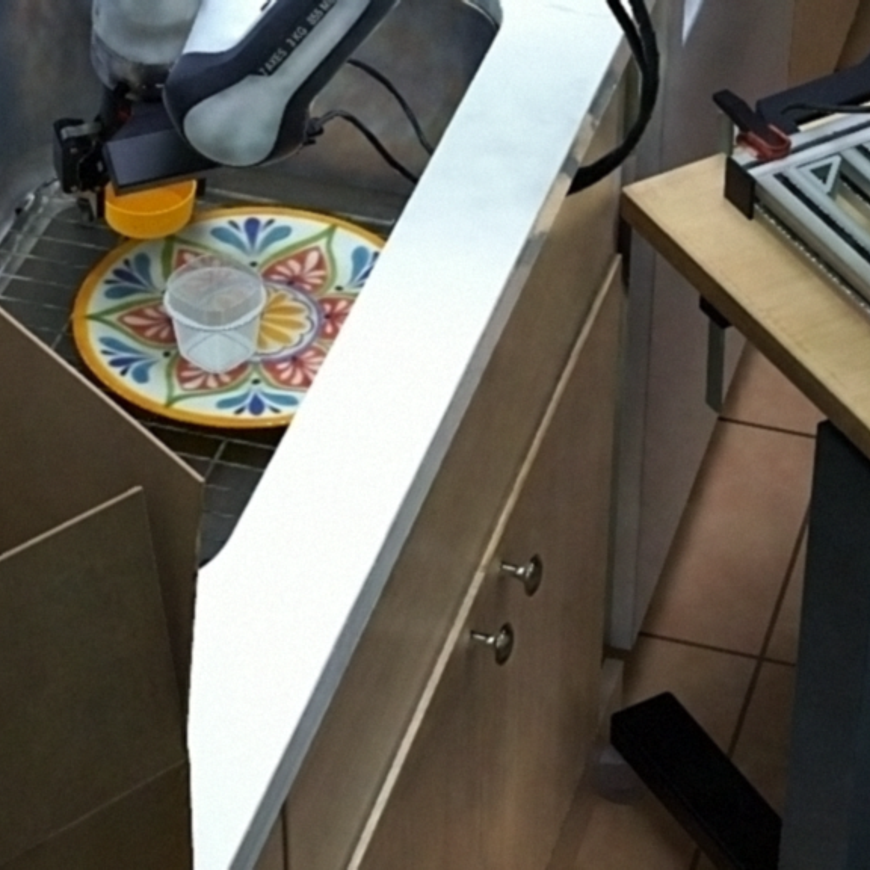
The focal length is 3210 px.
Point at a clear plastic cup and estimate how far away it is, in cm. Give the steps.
Pixel: (210, 298)
Edge pixels: (200, 256), (238, 364)
Size in the image = sqrt((238 - 200)**2 + (364 - 256)**2) = 114 px
Actual size ~ 8.4 cm
Distance from the camera = focal length * actual size / size in the image = 3210 * 8.4 / 114 = 236.5 cm
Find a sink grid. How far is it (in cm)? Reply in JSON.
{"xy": [85, 221], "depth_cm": 253.4}
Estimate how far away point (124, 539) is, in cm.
144.4
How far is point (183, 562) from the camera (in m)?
1.47
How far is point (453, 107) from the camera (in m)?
2.45
